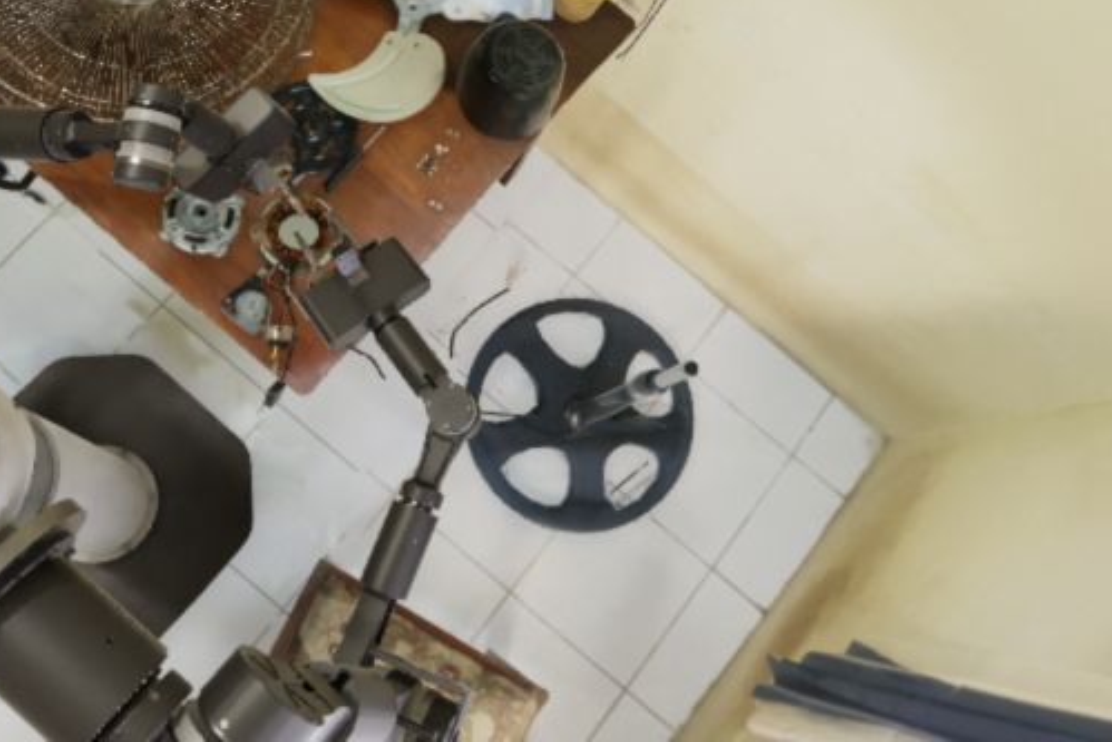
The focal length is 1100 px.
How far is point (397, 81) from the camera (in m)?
1.58
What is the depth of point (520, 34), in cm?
151.1
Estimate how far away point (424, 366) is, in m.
1.30
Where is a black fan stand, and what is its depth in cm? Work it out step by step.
Location: (578, 420)
Edges: (568, 534), (589, 298)
Size in pixels = √((589 - 568)² + (534 - 298)²) = 237 px
Real size ≈ 48.5 cm
Depth = focal length × real size / size in pixels = 1100 × 48.5 / 237 = 225.1 cm
